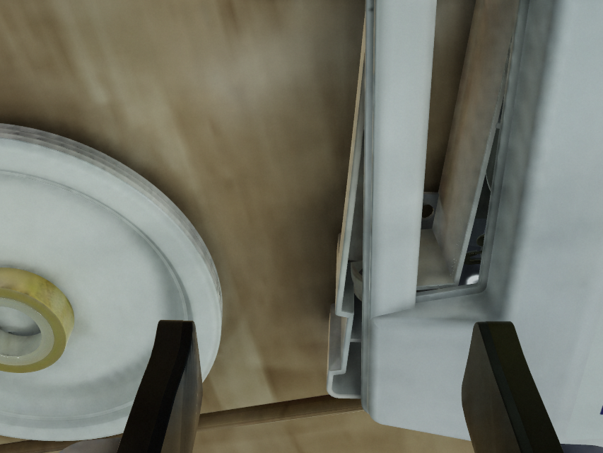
- I'd like the distance from the camera to the spot at pixel <512, 336>. Roughly is fine.
- 12 cm
- What's the front-to-back distance from the spot at pixel <346, 23> to the spot at pixel <149, 251>, relative to the camera? Roughly is fine.
- 4 cm
- the spot at pixel <226, 7> further than 9.7 cm from cam
- yes
- Guess how far the spot at pixel <555, 132> is from the lens. Roughly is fine.
- 17 cm
- closest to cam between the spot at pixel <360, 307> and the spot at pixel <364, 186>?
- the spot at pixel <364, 186>
- Kindly provide the distance between the spot at pixel <364, 186> and the spot at pixel <346, 23>. Roughly is fine.
- 6 cm
- Taking depth into account, what's the distance between the spot at pixel <226, 7> and the spot at pixel <149, 251>? Roughly is fine.
- 10 cm
